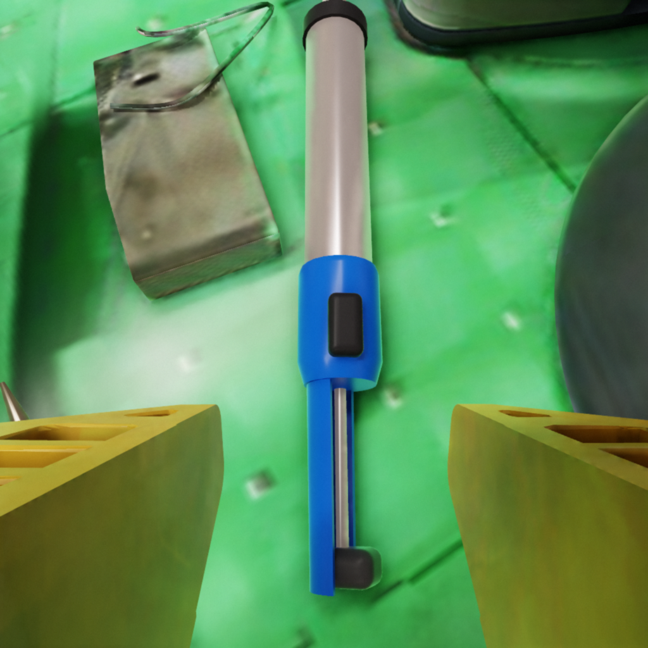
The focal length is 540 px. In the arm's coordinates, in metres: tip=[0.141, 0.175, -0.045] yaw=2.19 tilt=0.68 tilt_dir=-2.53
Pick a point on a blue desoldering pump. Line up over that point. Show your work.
Blue desoldering pump: at (328, 312)
Going straight down, the gripper lands at: (329, 462)
Offset right in the picture ≈ 0.000 m
Offset up in the picture ≈ 0.037 m
Picture right, in the arm's axes = (cos(yaw), sin(yaw)) = (cos(2.19), sin(2.19)) = (-0.580, 0.814)
Picture up, in the arm's axes = (-sin(yaw), cos(yaw)) = (-0.814, -0.580)
Move = offset right · picture right + offset up · picture up = 0.000 · (-0.580, 0.814) + 0.037 · (-0.814, -0.580) = (-0.030, -0.021) m
Goal = tip + move = (0.141, 0.175) + (-0.030, -0.021) = (0.111, 0.154) m
Distance to move = √((-0.030)² + (-0.021)²) = 0.037 m
Lined up already (within 0.02 m)? 0.037 ≥ 0.02, so no
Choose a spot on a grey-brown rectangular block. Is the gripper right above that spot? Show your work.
Grey-brown rectangular block: at (162, 155)
Going straight down, the gripper lands at: (329, 462)
Offset right in the picture ≈ -0.050 m
Offset up in the picture ≈ 0.092 m
Picture right, in the arm's axes = (cos(yaw), sin(yaw)) = (cos(2.19), sin(2.19)) = (-0.580, 0.814)
Picture up, in the arm's axes = (-sin(yaw), cos(yaw)) = (-0.814, -0.580)
Move = offset right · picture right + offset up · picture up = -0.050 · (-0.580, 0.814) + 0.092 · (-0.814, -0.580) = (-0.046, -0.094) m
Goal = tip + move = (0.141, 0.175) + (-0.046, -0.094) = (0.095, 0.081) m
Distance to move = √((-0.046)² + (-0.094)²) = 0.105 m
Lined up (within 0.02 m)? 0.105 ≥ 0.02, so no
